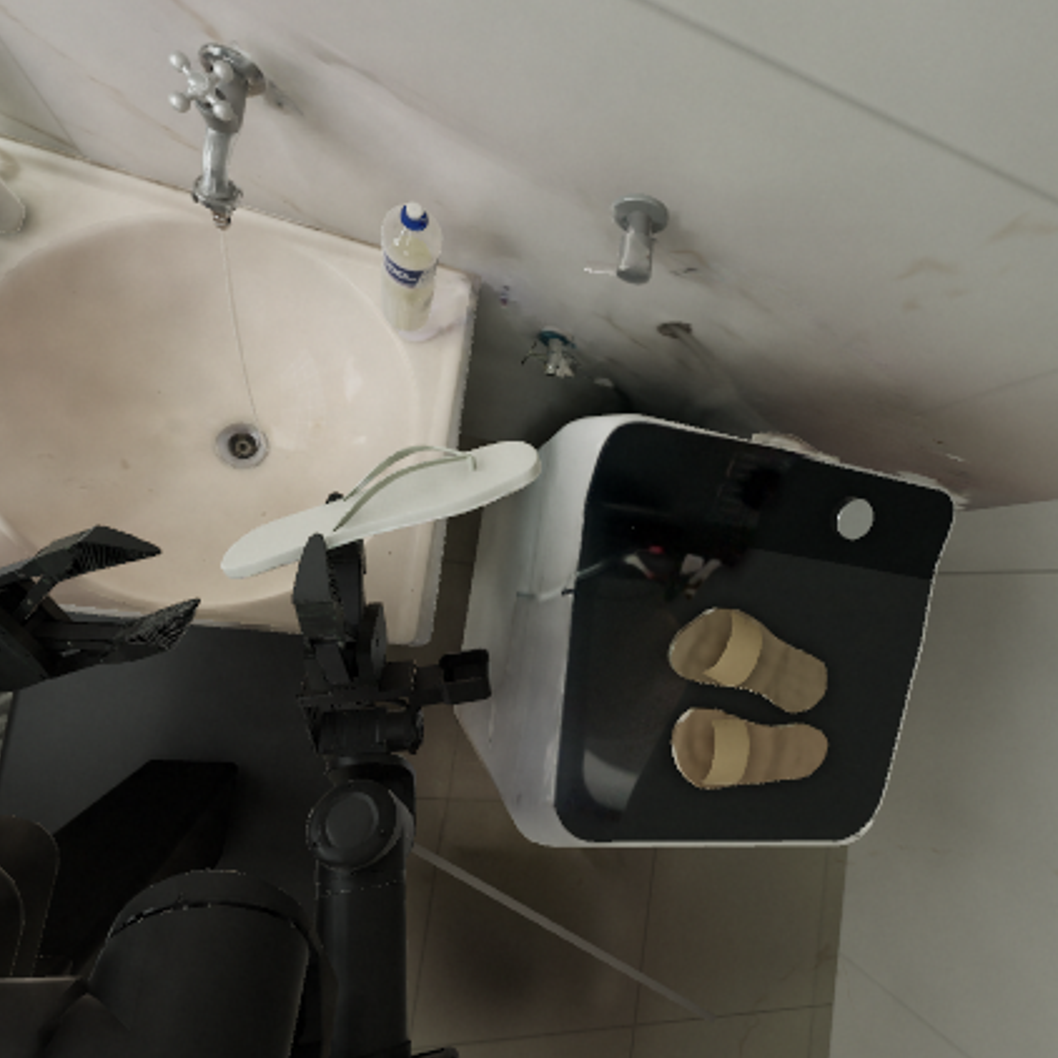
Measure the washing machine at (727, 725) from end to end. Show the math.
Physical size ≈ 43.1 cm
Endpoints: (707, 841), (758, 549)
Size in the image = √((758 - 707)² + (841 - 549)²) = 296 px
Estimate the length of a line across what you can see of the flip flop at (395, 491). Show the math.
Physical size ≈ 26.5 cm
Endpoints: (238, 539), (536, 449)
Size in the image = √((536 - 238)² + (539 - 449)²) = 311 px
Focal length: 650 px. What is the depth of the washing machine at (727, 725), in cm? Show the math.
Distance = focal length · physical size / size in the image = 650 · 43.1 / 296 = 94.6 cm
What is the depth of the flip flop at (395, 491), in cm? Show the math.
Distance = focal length · physical size / size in the image = 650 · 26.5 / 311 = 55.4 cm
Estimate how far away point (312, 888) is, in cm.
125.8
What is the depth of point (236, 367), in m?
0.895
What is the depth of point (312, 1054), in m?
0.320
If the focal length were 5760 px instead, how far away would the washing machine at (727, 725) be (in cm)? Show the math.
Distance = focal length · physical size / size in the image = 5760 · 43.1 / 296 = 838.7 cm
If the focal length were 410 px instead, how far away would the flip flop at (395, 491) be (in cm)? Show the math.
Distance = focal length · physical size / size in the image = 410 · 26.5 / 311 = 34.9 cm
